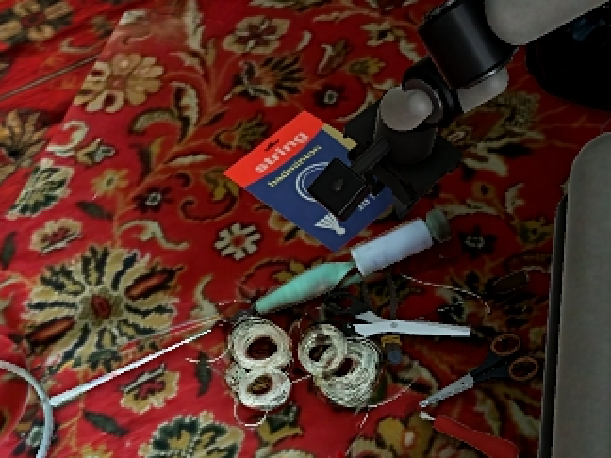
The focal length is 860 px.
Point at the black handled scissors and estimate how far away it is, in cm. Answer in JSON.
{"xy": [361, 308], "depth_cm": 82.1}
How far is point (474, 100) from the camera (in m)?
0.690
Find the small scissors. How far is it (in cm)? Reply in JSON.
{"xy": [459, 387], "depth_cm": 77.4}
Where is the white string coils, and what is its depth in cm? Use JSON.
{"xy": [359, 353], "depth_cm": 80.2}
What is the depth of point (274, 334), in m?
0.796
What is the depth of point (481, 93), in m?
0.678
